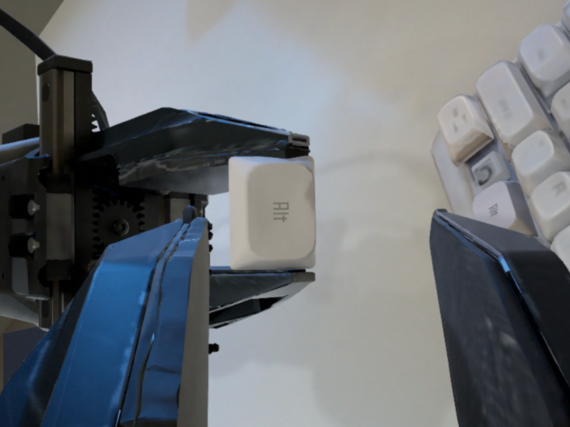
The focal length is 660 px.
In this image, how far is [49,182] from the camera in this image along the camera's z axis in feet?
0.58

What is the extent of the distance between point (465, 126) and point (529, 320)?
18.2cm

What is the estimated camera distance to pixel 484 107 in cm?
24.0

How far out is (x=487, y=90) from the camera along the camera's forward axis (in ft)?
0.78

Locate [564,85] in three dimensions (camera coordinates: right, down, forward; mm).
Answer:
(89, -41, 211)

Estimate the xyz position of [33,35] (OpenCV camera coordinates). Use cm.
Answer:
(-9.0, -6.4, 23.7)

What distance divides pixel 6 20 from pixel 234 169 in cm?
13.5

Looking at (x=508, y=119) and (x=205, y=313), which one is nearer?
(x=205, y=313)

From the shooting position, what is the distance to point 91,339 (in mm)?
63

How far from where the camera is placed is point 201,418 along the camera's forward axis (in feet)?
0.26

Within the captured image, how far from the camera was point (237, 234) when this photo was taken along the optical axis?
13.2 cm

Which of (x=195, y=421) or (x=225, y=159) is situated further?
(x=225, y=159)

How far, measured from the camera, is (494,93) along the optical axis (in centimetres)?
23.5

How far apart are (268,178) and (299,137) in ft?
0.04

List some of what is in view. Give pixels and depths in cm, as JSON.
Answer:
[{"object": "white keycap", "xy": [288, 240], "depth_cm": 13.0}]

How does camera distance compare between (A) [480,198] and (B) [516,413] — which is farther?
(A) [480,198]

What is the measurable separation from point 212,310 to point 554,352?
3.51 inches

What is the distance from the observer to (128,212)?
195 millimetres
